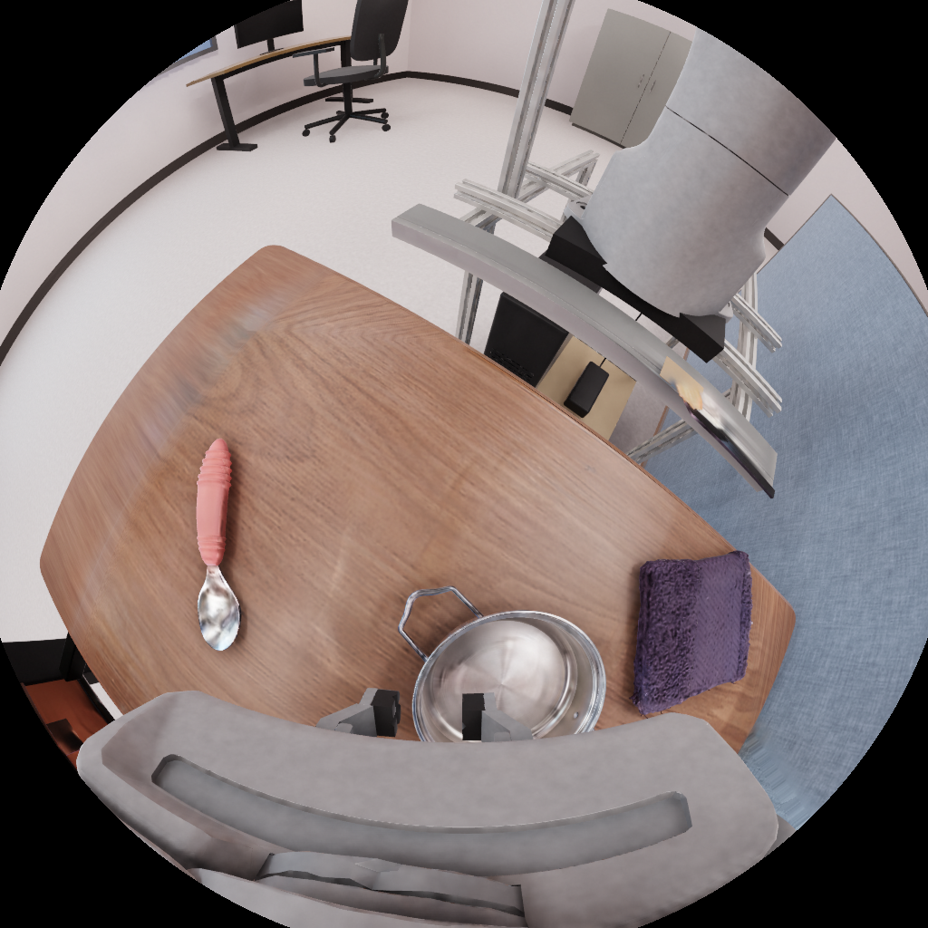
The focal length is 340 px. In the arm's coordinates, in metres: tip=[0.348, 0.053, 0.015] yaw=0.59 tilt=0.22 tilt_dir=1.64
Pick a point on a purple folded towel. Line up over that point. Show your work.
Purple folded towel: at (704, 636)
Where the gripper would land: (430, 681)
Gap right in the picture: about 0.180 m
Gap up in the picture: about 0.006 m
Picture right, in the arm's axes = (cos(yaw), sin(yaw)) = (cos(0.59), sin(0.59)) = (0.831, 0.556)
Picture up, in the arm's axes = (-sin(yaw), cos(yaw)) = (-0.556, 0.831)
Move = gap right * picture right + gap up * picture up = 0.180 * (0.831, 0.556) + 0.006 * (-0.556, 0.831) = (0.146, 0.105) m
Target = tip + move = (0.348, 0.053) + (0.146, 0.105) = (0.494, 0.158) m
Distance to move = sqrt(0.146^2 + 0.105^2) = 0.180 m
Lined up before the move (within 0.02 m)? 0.180 >= 0.02, so no
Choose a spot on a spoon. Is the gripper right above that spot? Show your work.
Spoon: at (210, 520)
Where the gripper would land: (430, 681)
Gap right in the picture: about -0.129 m
Gap up in the picture: about 0.082 m
Picture right, in the arm's axes = (cos(yaw), sin(yaw)) = (cos(0.59), sin(0.59)) = (0.831, 0.556)
Picture up, in the arm's axes = (-sin(yaw), cos(yaw)) = (-0.556, 0.831)
Move = gap right * picture right + gap up * picture up = -0.129 * (0.831, 0.556) + 0.082 * (-0.556, 0.831) = (-0.153, -0.004) m
Target = tip + move = (0.348, 0.053) + (-0.153, -0.004) = (0.195, 0.049) m
Distance to move = sqrt((-0.153)^2 + (-0.004)^2) = 0.153 m
Lined up (within 0.02 m)? 0.153 >= 0.02, so no
